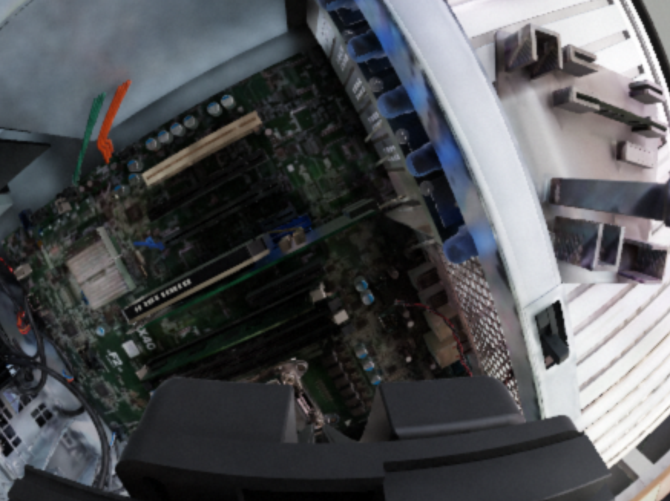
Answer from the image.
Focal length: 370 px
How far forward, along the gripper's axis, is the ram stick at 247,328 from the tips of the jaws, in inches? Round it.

3 inches

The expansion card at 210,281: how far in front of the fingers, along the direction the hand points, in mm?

51 millimetres

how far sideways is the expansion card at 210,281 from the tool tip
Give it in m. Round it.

Left by 0.05 metres

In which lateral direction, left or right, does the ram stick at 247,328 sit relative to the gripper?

Left

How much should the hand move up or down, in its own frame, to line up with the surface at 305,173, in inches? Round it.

Up by 3 inches

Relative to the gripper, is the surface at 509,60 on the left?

No

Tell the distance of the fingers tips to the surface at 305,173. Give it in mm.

157 millimetres

